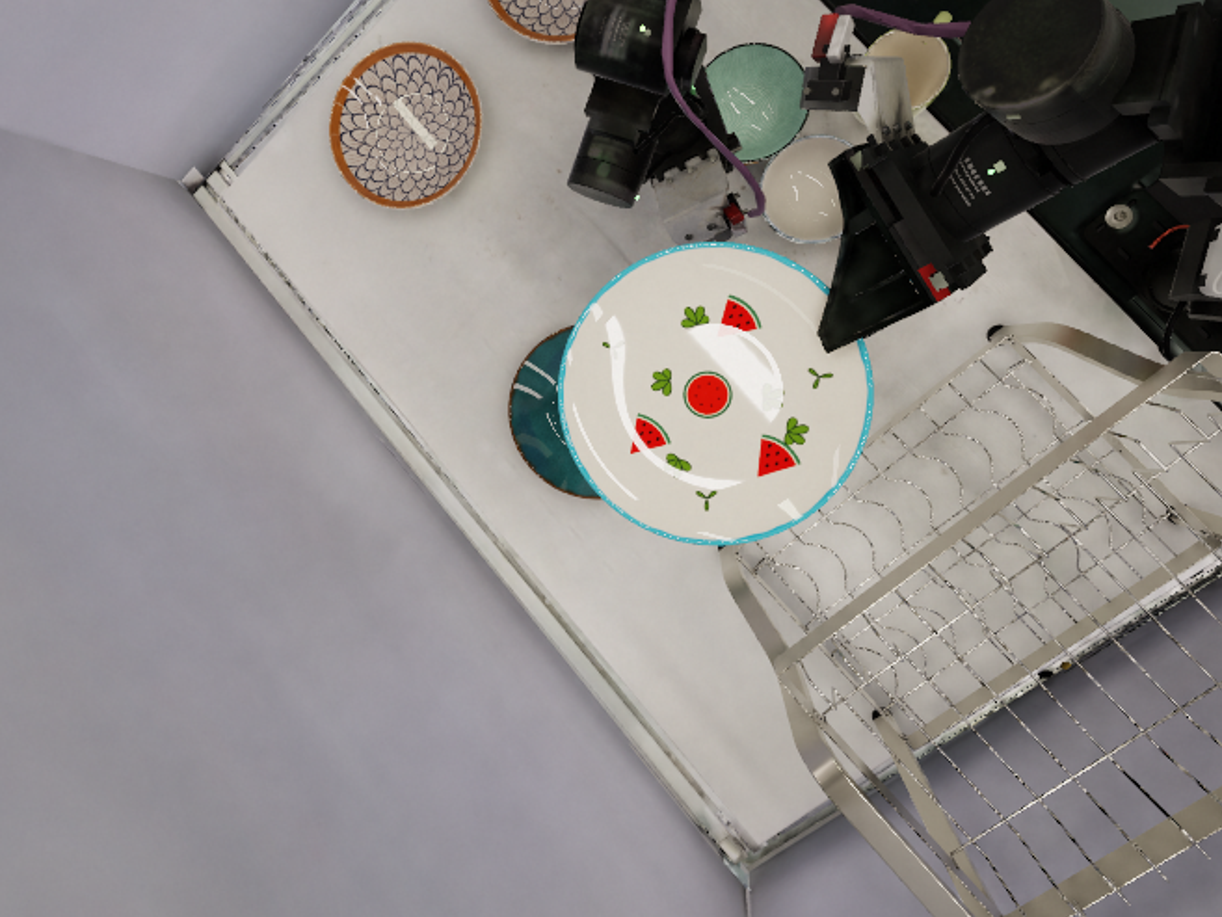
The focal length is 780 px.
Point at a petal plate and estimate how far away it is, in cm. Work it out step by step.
Pixel: (413, 153)
Edges: (406, 41), (406, 209)
Size in pixels = 209 - 41 = 168 px
Real size: about 20.5 cm
Depth = focal length * real size / size in pixels = 780 * 20.5 / 168 = 95.2 cm
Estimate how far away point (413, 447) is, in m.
1.055
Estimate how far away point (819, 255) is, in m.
0.895
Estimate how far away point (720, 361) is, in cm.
53.6
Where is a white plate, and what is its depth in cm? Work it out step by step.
Pixel: (694, 354)
Edges: (558, 393), (874, 393)
Size in pixels = 874 - 558 = 316 px
Real size: about 20.8 cm
Depth = focal length * real size / size in pixels = 780 * 20.8 / 316 = 51.3 cm
